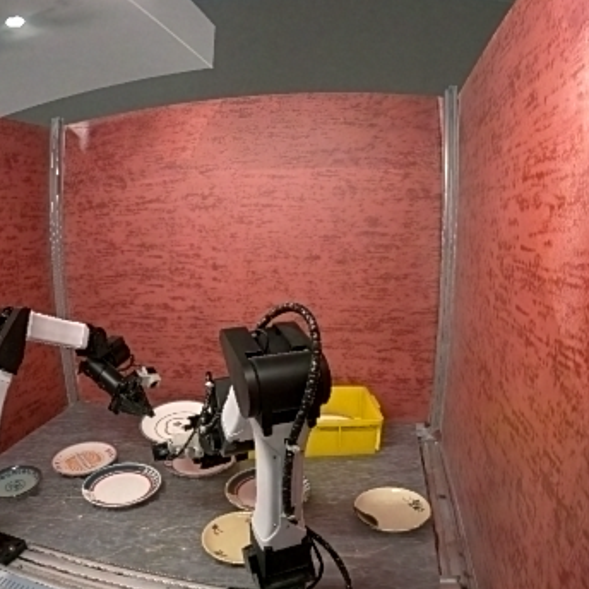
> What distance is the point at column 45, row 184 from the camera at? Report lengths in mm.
Approx. 1323 millimeters
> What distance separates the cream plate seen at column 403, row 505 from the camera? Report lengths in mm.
Approx. 828 millimeters
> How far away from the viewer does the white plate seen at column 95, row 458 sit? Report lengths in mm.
Approx. 1030 millimeters
